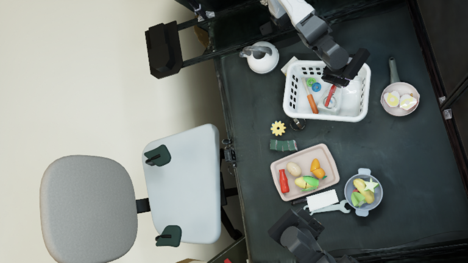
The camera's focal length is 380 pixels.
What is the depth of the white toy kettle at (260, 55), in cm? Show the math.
Real size ~ 12.0 cm
Opposite edges: (249, 66), (273, 45)
Size in the image = sqrt((273 - 249)**2 + (66 - 45)**2) = 32 px
Depth = focal length * real size / size in the image = 380 * 12.0 / 32 = 142.5 cm
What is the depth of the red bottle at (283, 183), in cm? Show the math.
Real size ~ 8.5 cm
Opposite edges: (281, 169), (285, 192)
Size in the image = sqrt((285 - 281)**2 + (192 - 169)**2) = 23 px
Depth = focal length * real size / size in the image = 380 * 8.5 / 23 = 140.4 cm
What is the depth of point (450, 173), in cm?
121.4
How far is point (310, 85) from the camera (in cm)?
138.4
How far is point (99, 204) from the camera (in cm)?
160.4
